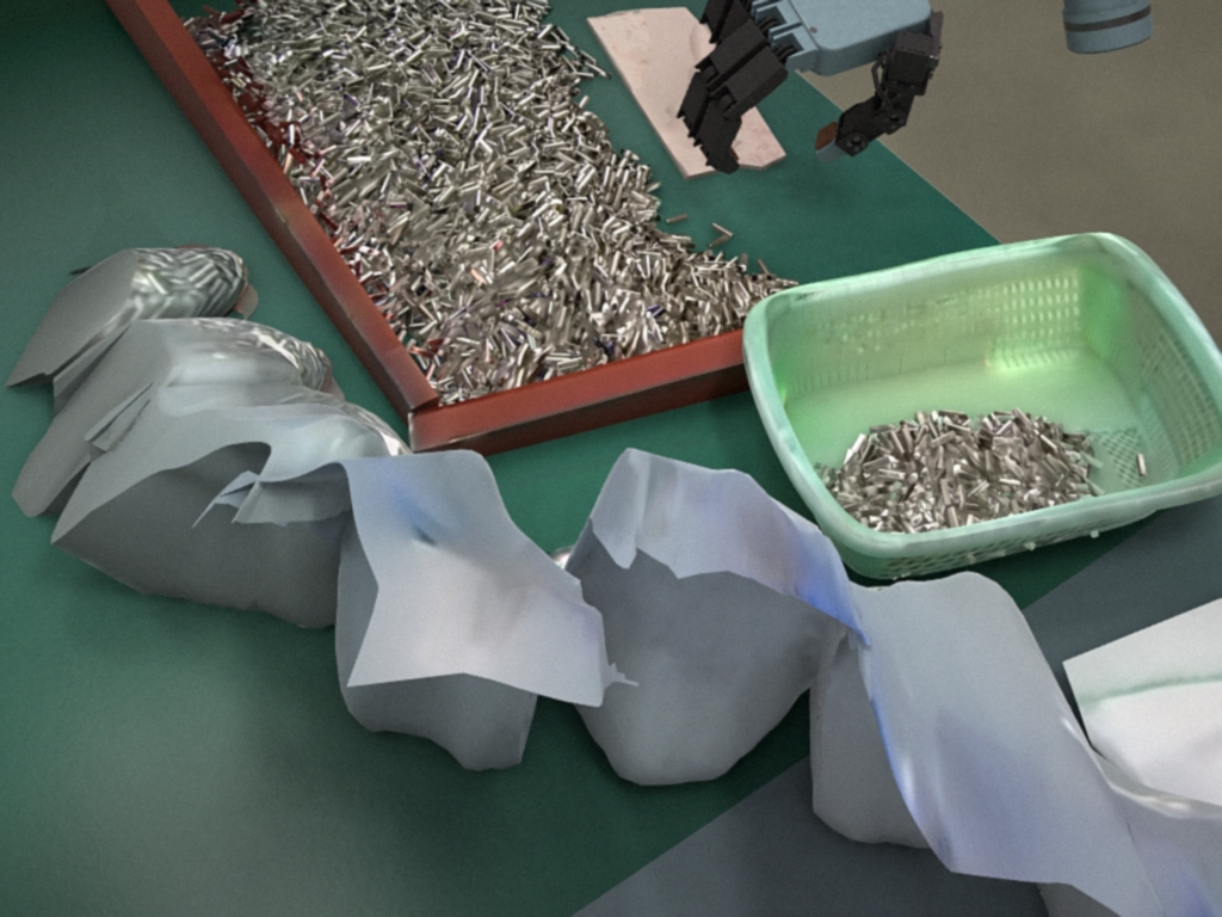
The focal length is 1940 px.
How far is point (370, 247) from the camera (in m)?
1.356
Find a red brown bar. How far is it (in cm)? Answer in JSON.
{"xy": [468, 425], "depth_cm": 126.1}
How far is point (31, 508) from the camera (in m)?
1.217
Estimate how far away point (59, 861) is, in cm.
107.1
